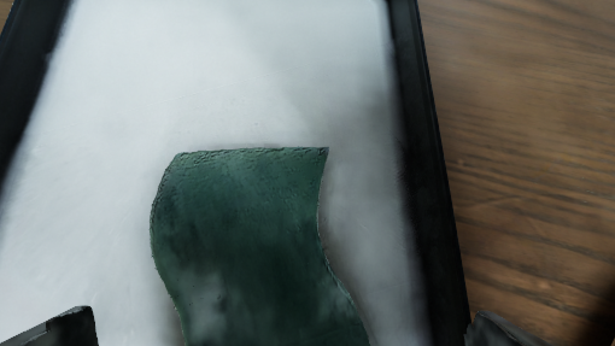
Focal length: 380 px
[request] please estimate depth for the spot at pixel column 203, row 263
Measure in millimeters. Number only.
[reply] 135
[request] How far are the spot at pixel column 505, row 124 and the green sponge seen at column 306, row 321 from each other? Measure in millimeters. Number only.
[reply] 155
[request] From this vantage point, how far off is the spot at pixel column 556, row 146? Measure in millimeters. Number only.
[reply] 206
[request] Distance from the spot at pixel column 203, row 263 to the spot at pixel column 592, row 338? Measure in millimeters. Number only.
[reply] 171
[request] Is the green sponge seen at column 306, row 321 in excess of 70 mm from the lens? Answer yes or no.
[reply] Yes
